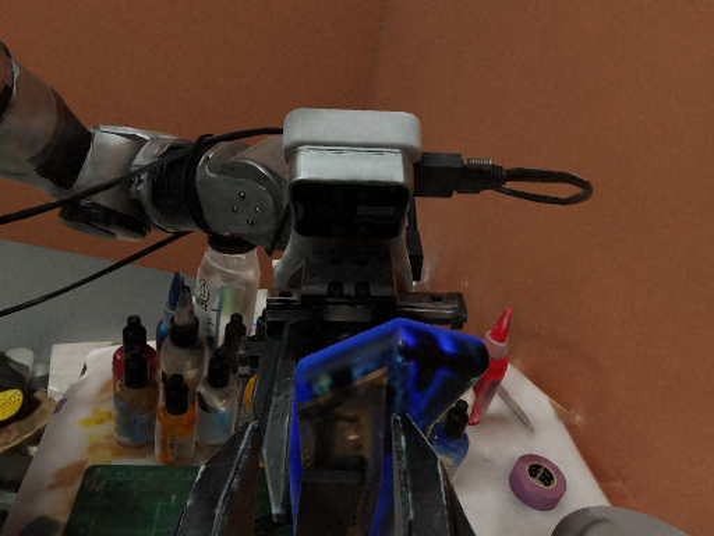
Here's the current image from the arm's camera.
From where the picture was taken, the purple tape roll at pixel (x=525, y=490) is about 44.0 cm away.
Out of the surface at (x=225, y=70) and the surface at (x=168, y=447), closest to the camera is the surface at (x=168, y=447).
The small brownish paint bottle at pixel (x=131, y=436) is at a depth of 40.5 cm.
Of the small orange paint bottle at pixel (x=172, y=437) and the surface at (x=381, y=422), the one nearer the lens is the surface at (x=381, y=422).
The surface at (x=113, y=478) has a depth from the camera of 39.1 cm.
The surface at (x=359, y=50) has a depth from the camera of 149.3 cm.
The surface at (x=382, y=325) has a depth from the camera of 12.2 cm.
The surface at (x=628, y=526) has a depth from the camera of 38.3 cm.
